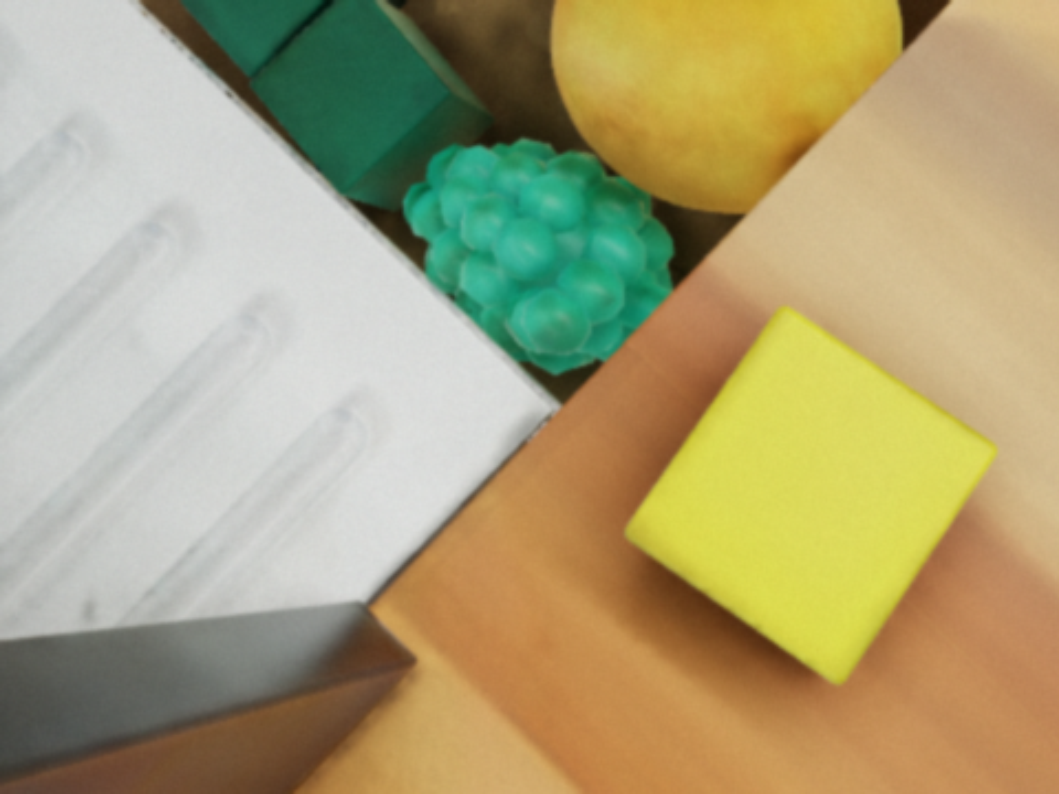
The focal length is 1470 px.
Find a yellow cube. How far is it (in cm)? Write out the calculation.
Position in the image: (779, 464)
Edge pixels: (730, 611), (892, 375)
Apparent span = sqrt((892 - 730)^2 + (611 - 375)^2) = 286 px
Actual span: about 3.1 cm
Depth = focal length * actual span / apparent span = 1470 * 3.1 / 286 = 15.9 cm
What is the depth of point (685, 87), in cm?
23.5
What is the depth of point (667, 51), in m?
0.234
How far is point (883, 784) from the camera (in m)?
0.182
